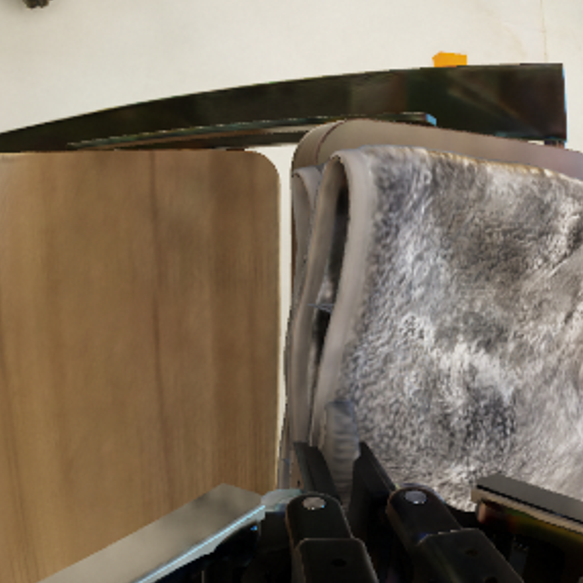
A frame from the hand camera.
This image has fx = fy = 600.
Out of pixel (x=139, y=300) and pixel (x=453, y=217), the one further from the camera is pixel (x=139, y=300).
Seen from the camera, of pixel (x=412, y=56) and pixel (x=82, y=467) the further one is pixel (x=412, y=56).
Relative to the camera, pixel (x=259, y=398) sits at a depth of 31.7 centimetres.
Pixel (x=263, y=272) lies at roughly 30.9 centimetres from the camera.
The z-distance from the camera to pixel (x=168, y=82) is 96.5 centimetres.
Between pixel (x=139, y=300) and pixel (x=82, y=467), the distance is 9.0 centimetres.
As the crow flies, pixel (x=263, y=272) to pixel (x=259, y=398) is 6.8 centimetres.
